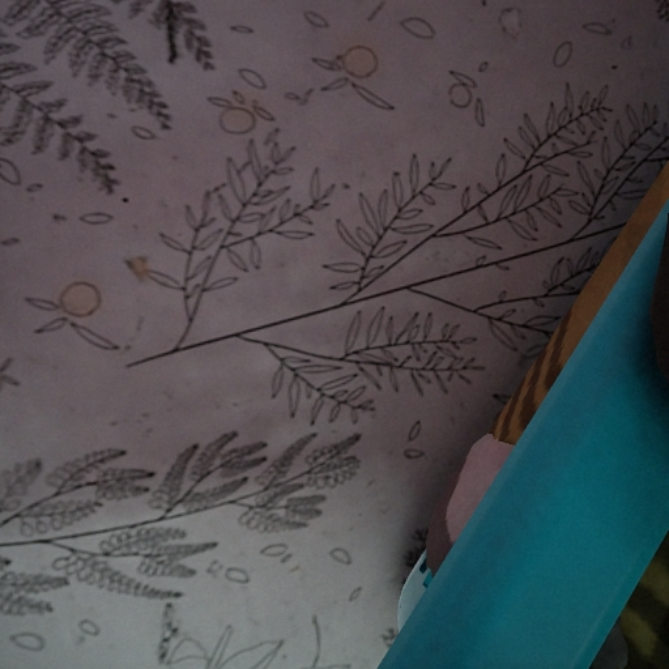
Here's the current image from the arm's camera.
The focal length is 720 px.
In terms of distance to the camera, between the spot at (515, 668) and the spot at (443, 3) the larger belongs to the spot at (443, 3).
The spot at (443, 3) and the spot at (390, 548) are 5.3 inches apart.
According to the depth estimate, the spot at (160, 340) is 6.5 inches from the camera.
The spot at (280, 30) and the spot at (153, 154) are 1.7 inches apart.
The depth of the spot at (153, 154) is 6.6 inches.
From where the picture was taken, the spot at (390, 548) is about 6.8 inches away.
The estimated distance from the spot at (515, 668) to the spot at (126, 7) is 6.4 inches.
